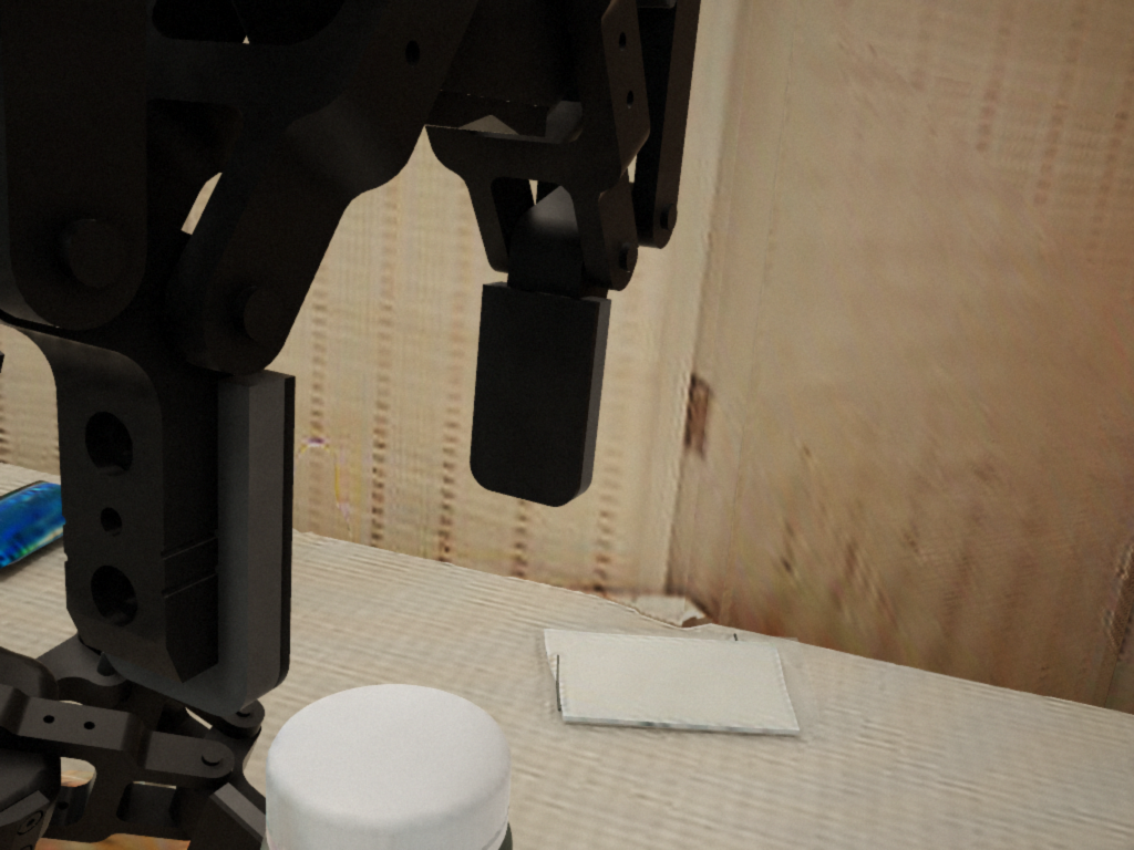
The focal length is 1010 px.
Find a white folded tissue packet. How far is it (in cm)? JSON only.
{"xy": [735, 681], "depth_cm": 54.8}
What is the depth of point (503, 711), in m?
0.510
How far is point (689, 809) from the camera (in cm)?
44.7
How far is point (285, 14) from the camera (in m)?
0.107
